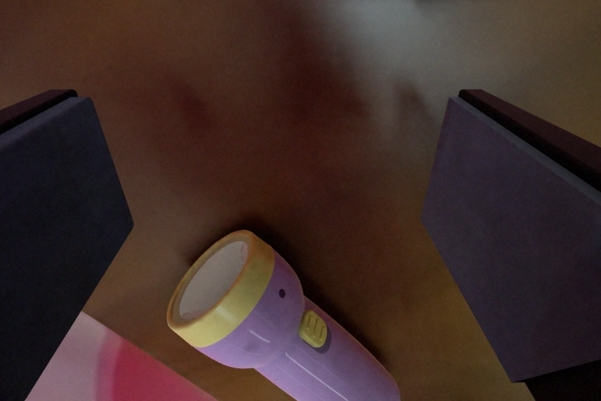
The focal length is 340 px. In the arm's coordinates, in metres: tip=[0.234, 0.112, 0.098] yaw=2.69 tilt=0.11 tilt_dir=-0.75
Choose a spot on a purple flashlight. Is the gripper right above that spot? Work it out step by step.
Purple flashlight: at (312, 354)
Spot straight below the gripper: (297, 99)
Error right in the picture ≈ 0.008 m
Error up in the picture ≈ -0.090 m
Picture right, in the arm's axes = (cos(yaw), sin(yaw)) = (cos(2.69), sin(2.69)) = (-0.900, 0.436)
Picture up, in the arm's axes = (-sin(yaw), cos(yaw)) = (-0.436, -0.900)
Move = error right × picture right + error up × picture up = 0.008 × (-0.900, 0.436) + (-0.090) × (-0.436, -0.900) = (0.032, 0.084) m
Goal = tip + move = (0.234, 0.112) + (0.032, 0.084) = (0.266, 0.196) m
Length of the move = √(0.032² + 0.084²) = 0.090 m
Lined up (within 0.02 m)? 0.090 ≥ 0.02, so no
